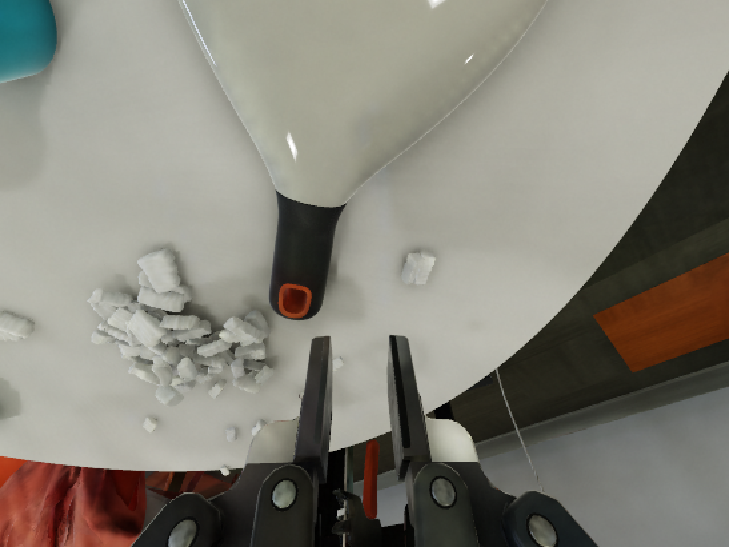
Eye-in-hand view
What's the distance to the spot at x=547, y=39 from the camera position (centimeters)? about 12.6 centimeters
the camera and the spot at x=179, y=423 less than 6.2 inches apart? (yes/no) no
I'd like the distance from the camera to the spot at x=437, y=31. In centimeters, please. about 9.7 centimeters
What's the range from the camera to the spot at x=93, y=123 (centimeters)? about 14.2 centimeters
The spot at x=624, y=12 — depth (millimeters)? about 121 millimeters
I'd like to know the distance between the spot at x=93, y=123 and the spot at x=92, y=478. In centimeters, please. about 83.6 centimeters
